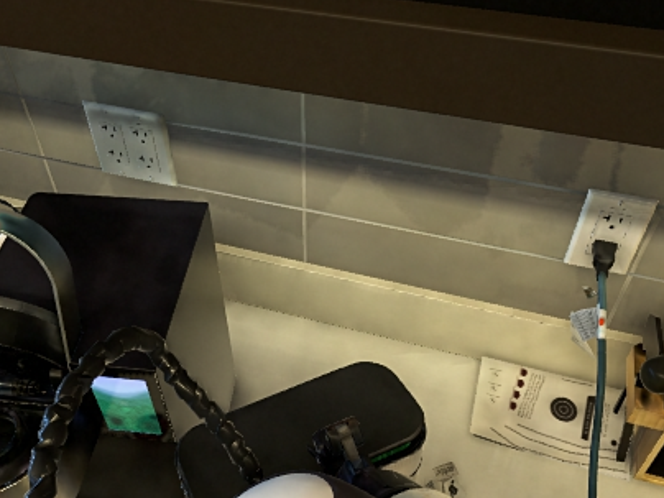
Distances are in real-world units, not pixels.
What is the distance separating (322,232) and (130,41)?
0.566 metres

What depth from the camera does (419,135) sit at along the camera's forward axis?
81.4cm

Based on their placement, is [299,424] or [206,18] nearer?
[206,18]

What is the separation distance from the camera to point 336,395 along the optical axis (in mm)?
714

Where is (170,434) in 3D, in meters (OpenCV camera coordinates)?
(-0.160, 0.183, 0.679)

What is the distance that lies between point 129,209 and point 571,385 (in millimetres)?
634

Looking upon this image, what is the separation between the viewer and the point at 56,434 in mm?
280

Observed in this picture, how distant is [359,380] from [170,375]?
396 millimetres

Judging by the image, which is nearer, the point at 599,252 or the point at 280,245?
the point at 599,252

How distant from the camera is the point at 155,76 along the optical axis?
2.825ft

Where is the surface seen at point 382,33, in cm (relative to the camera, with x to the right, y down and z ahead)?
(2.4, -10.8, 36.8)

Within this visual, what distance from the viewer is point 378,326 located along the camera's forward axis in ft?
3.410

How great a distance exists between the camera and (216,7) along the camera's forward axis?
1.257 feet

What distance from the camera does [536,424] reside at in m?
0.945

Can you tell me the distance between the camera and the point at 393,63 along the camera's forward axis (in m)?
0.377

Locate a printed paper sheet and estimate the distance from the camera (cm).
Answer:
[551, 416], 95.3 cm

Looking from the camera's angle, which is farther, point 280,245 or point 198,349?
point 280,245

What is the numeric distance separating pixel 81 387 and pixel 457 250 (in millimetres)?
673
